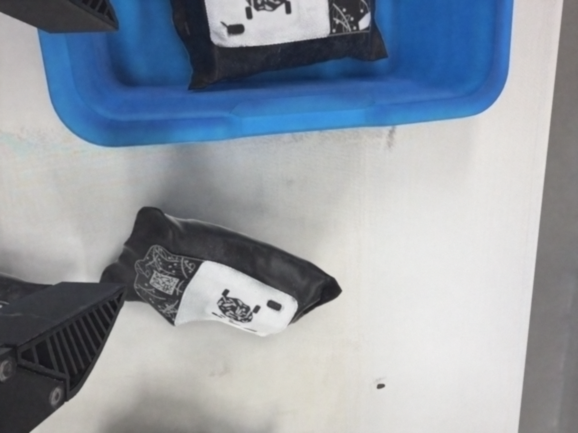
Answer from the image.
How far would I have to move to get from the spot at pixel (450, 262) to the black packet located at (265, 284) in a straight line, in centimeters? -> Around 17.2cm.
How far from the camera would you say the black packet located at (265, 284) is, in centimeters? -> Around 28.7cm.
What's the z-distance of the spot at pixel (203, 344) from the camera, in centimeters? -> Around 33.7cm.
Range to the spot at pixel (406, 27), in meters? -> Around 0.320m.
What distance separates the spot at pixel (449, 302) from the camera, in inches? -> Around 15.5in.
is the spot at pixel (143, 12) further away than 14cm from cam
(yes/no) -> Yes.
